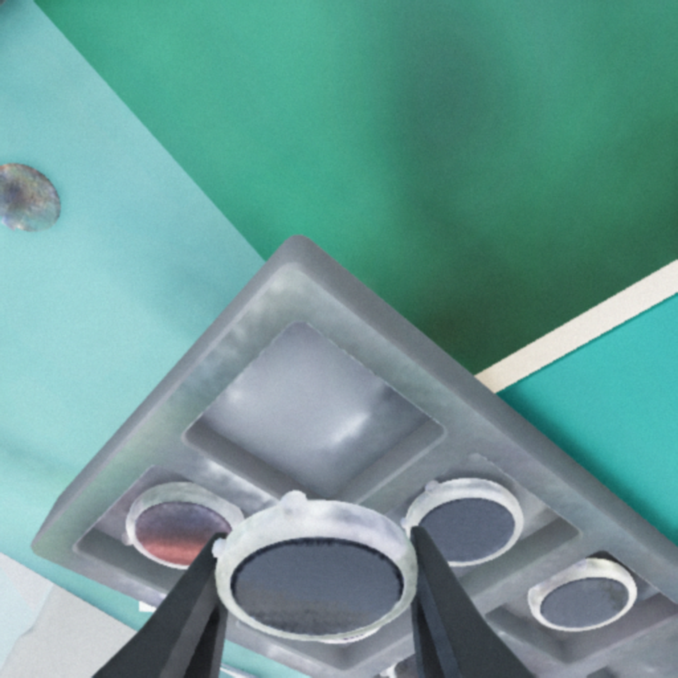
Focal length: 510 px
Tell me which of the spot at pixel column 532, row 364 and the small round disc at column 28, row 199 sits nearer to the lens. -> The spot at pixel column 532, row 364.
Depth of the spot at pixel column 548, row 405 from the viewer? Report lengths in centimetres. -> 19.4 centimetres.
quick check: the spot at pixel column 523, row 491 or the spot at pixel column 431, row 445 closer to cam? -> The spot at pixel column 431, row 445.
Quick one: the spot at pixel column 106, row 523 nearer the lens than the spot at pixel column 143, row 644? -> No.
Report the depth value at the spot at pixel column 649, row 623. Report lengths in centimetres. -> 23.0 centimetres.
